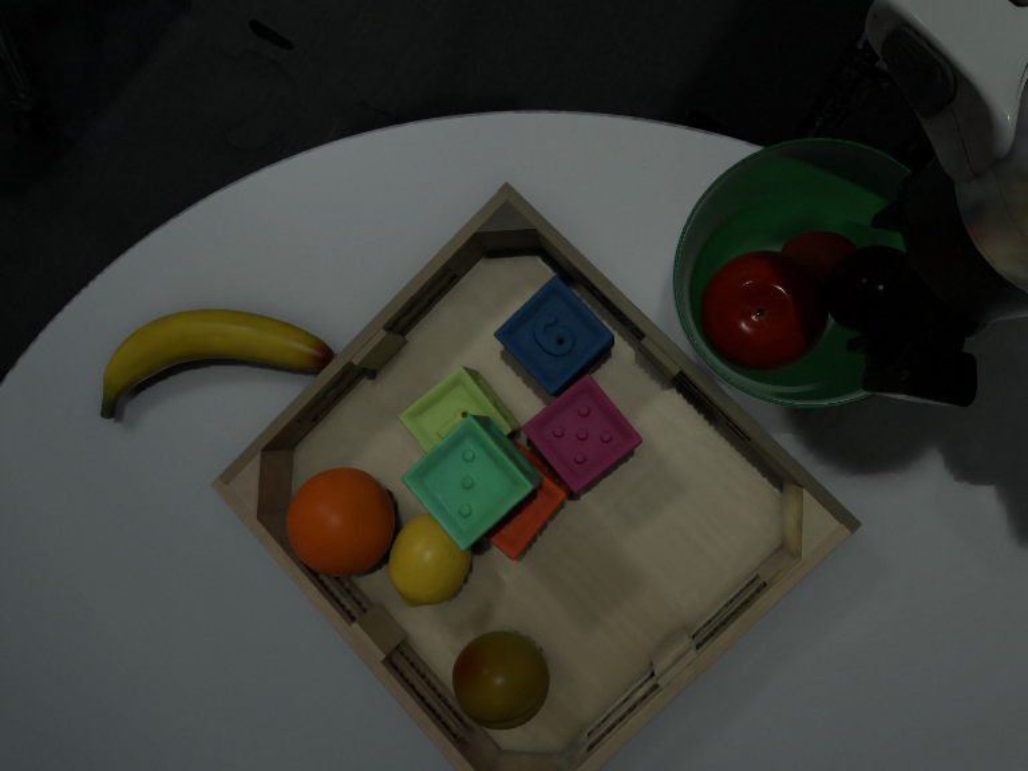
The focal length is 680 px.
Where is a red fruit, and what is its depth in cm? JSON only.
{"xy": [738, 312], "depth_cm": 39.4}
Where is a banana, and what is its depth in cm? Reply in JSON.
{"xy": [161, 347], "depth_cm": 48.3}
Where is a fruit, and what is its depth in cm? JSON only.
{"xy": [494, 660], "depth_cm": 41.7}
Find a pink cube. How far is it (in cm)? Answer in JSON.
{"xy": [596, 431], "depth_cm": 41.8}
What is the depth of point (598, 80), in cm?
123.7
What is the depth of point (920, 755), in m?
0.432
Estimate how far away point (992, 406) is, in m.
0.438
